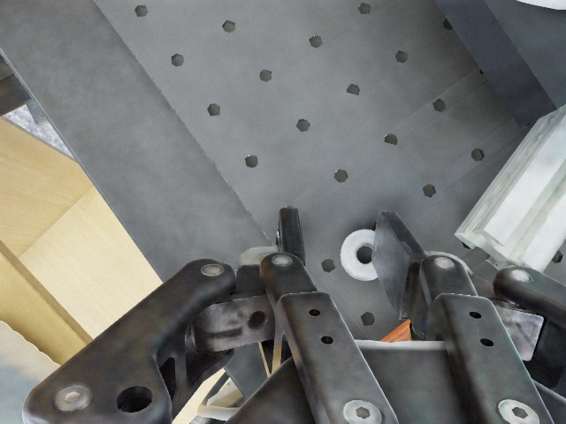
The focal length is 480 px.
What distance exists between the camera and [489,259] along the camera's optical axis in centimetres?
18.6

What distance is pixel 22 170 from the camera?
670 mm

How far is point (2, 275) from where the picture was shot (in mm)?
259

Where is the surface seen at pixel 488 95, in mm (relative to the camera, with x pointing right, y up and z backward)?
(85, 48, -196)

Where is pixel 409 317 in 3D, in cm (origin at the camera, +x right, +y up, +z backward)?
(3.7, -3.1, -14.0)

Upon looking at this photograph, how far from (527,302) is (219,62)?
0.462ft

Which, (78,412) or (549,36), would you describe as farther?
(549,36)

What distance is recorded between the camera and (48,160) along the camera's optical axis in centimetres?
70.6

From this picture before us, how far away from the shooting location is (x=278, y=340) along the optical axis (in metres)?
0.108

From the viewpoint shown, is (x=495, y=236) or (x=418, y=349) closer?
(x=418, y=349)

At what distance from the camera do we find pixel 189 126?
189mm

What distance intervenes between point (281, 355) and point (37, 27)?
0.180 meters

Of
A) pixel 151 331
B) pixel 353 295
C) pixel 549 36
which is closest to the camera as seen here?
pixel 151 331

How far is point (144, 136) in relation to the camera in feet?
0.655

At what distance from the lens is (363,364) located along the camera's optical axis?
8.5 cm

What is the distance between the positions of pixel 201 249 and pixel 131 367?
0.109m
